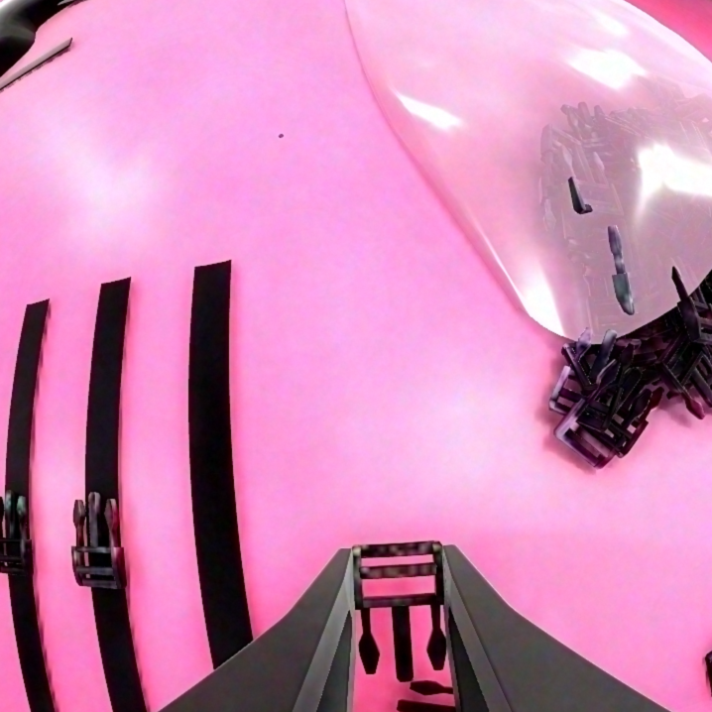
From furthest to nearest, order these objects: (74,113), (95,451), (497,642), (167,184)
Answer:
(74,113)
(167,184)
(95,451)
(497,642)

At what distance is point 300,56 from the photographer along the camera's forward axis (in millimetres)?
241

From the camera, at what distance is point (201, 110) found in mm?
228

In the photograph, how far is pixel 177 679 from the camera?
0.414 ft

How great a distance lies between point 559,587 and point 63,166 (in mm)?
334

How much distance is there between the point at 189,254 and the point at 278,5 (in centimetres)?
24.2

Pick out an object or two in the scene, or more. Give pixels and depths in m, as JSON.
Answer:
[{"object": "black strip", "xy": [101, 423], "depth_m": 0.161}, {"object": "clear plastic bag", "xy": [532, 70], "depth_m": 0.166}, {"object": "black plastic buckle", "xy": [438, 639], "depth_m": 0.091}]

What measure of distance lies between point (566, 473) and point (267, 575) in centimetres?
10.9

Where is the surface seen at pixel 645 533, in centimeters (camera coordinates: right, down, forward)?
(10.2, 6.4, 13.0)

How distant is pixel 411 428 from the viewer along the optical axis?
15.3cm

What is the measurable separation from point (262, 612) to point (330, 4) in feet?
1.225

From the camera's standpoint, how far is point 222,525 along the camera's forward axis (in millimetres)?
144

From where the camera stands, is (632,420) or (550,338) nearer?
(632,420)

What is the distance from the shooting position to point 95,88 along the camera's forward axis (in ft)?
0.849

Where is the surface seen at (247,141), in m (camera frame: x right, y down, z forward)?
(-0.058, -0.110, 0.213)

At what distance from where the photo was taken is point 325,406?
0.159 meters

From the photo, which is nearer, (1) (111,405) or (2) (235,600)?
(2) (235,600)

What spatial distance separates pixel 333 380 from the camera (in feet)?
0.531
